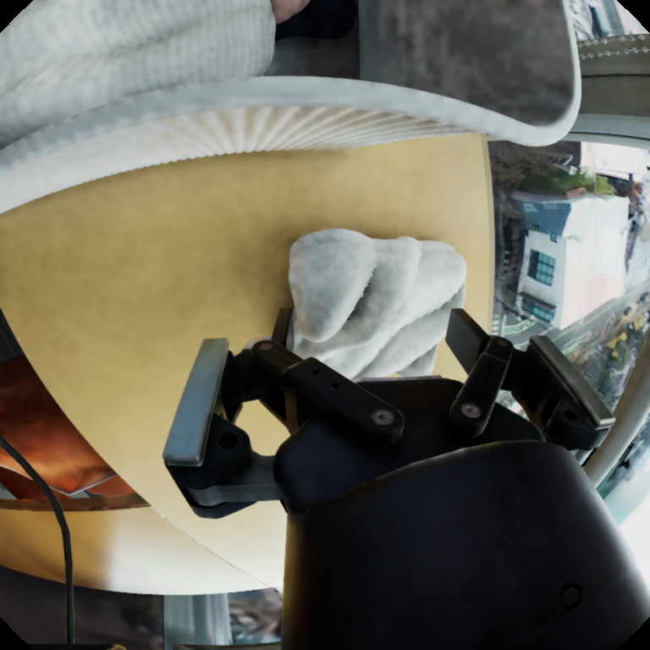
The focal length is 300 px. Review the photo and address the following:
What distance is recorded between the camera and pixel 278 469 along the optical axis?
6.9 centimetres

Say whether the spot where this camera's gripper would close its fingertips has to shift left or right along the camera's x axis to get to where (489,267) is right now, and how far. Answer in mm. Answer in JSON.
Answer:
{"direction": "right", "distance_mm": 130}

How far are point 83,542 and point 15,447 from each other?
321mm

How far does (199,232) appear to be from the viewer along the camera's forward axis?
0.612ft

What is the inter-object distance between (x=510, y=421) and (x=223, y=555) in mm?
550

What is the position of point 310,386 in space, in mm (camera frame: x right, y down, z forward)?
(-4, 18, 88)

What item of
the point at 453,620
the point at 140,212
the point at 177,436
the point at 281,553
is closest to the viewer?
the point at 453,620

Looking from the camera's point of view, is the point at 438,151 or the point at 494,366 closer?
the point at 494,366

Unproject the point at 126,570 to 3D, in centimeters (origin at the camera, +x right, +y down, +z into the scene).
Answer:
(-43.8, 54.1, 40.2)

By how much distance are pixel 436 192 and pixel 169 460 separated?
0.782 feet

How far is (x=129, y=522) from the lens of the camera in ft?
1.034

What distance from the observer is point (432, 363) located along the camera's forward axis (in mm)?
240

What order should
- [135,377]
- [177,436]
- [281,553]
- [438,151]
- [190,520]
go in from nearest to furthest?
1. [177,436]
2. [438,151]
3. [135,377]
4. [190,520]
5. [281,553]

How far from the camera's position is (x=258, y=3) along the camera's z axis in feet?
0.232

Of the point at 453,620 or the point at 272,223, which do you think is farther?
the point at 272,223

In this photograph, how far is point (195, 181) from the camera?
0.171 metres

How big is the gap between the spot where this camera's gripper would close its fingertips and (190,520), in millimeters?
389

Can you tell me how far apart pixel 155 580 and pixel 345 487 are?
2.565 ft

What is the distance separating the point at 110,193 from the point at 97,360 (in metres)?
0.139

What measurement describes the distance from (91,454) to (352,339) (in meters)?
0.396

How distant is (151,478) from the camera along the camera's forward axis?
0.279m

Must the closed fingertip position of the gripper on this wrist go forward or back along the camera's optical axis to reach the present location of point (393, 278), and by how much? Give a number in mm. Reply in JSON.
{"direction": "back", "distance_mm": 23}

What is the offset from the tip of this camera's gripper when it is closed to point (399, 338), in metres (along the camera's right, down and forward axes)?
(0.031, 0.017, 0.052)

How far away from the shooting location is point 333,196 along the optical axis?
0.197 meters

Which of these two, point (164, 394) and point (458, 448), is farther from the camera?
point (164, 394)

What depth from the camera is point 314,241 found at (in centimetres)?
16.4

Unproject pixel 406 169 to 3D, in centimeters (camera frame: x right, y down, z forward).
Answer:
(6.1, -11.5, 19.8)
